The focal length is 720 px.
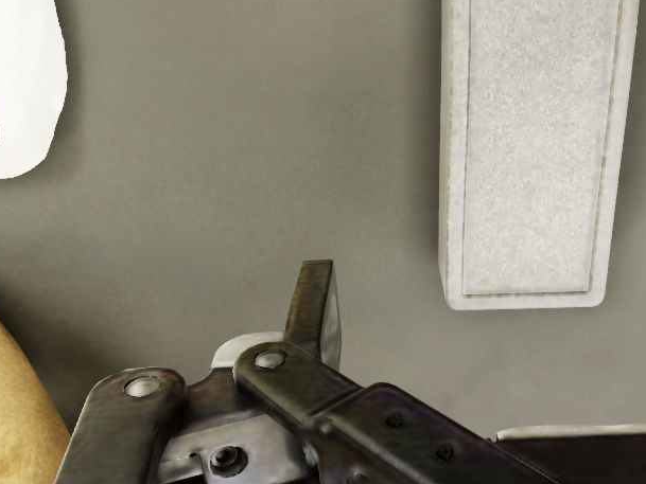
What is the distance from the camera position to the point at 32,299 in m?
0.27

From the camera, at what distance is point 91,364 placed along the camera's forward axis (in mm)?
275

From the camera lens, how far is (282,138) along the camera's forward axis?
23.7 centimetres

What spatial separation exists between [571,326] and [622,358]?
25mm

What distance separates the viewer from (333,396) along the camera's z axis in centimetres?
10.3

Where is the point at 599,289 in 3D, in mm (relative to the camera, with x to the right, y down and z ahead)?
(86, 15, 217)

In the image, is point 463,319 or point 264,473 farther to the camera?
point 463,319

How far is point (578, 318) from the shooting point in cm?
25.5

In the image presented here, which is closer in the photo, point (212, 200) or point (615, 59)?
point (615, 59)

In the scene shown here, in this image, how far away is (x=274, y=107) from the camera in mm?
234

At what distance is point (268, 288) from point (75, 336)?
0.240 feet

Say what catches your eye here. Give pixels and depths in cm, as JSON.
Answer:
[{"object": "grey block", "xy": [509, 82], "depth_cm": 19.8}]

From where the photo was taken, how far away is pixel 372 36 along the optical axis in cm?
22.3

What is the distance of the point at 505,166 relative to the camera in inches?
8.14

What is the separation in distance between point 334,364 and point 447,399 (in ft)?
0.46

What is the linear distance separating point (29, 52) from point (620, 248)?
0.20 meters

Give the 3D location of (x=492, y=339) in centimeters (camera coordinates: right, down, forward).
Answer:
(6.2, 3.6, 26.1)

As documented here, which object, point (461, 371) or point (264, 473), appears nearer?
point (264, 473)
